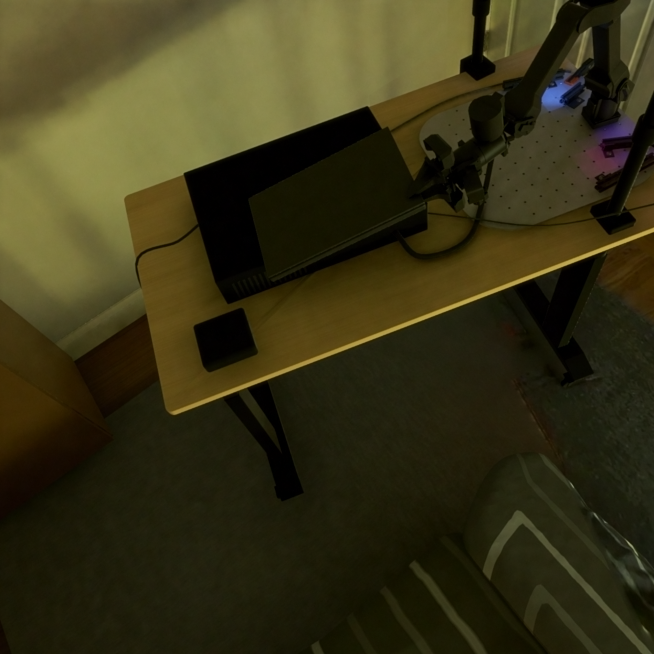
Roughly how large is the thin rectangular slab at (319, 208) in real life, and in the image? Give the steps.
Physical span ≈ 33.9 cm
Edges: (258, 238), (407, 167)
Apparent span = √((407 - 258)² + (238 - 167)²) = 165 px
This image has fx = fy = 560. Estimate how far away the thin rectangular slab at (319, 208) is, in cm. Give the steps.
Depth = focal length · physical span / apparent span = 560 · 33.9 / 165 = 115.1 cm
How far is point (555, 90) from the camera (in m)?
1.417
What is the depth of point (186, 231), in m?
1.380
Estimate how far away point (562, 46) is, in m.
0.991
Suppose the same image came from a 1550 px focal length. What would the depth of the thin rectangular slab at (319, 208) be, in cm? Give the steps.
Depth = focal length · physical span / apparent span = 1550 · 33.9 / 165 = 318.5 cm
